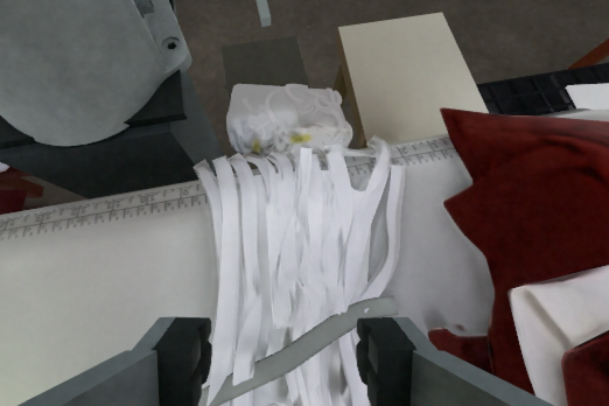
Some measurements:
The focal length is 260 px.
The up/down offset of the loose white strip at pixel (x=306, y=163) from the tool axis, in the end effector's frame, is 5.8 centimeters up.
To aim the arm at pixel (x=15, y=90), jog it 16.9 centimeters left and 10.3 centimeters up.
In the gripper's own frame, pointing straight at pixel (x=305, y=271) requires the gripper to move down.
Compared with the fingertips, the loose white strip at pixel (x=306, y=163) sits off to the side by 1.8 centimeters right.
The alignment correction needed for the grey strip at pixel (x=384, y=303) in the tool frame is 6.7 centimeters right and 3.4 centimeters down.
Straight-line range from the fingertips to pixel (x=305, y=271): 8.6 centimeters.
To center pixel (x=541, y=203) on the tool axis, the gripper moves 15.7 centimeters right and 3.3 centimeters up.
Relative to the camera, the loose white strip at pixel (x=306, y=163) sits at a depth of 19.1 centimeters.
